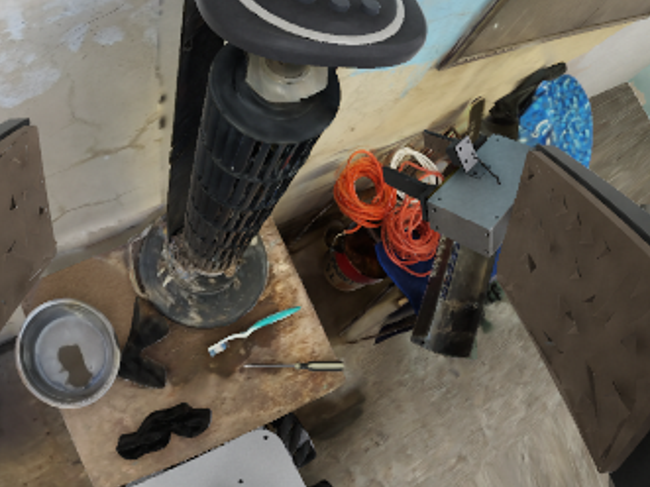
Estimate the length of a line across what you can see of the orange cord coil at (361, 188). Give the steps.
Actual size ≈ 18.1 cm
Edges: (351, 153), (373, 227)
Size in the image = √((373 − 351)² + (227 − 153)²) = 77 px
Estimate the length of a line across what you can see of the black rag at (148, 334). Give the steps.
Actual size ≈ 14.0 cm
Edges: (140, 384), (154, 306)
Size in the image = √((154 − 140)² + (384 − 306)²) = 79 px
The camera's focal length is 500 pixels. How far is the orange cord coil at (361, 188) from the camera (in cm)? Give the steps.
Distance from the camera = focal length × actual size ÷ size in the image = 500 × 18.1 ÷ 77 = 117.5 cm
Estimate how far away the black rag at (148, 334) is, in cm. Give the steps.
Distance from the camera = focal length × actual size ÷ size in the image = 500 × 14.0 ÷ 79 = 88.6 cm
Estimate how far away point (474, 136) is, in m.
1.199
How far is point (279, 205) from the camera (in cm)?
143.5
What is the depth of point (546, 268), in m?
0.066
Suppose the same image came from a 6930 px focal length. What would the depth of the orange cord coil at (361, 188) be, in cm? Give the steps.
Distance from the camera = focal length × actual size ÷ size in the image = 6930 × 18.1 ÷ 77 = 1629.0 cm
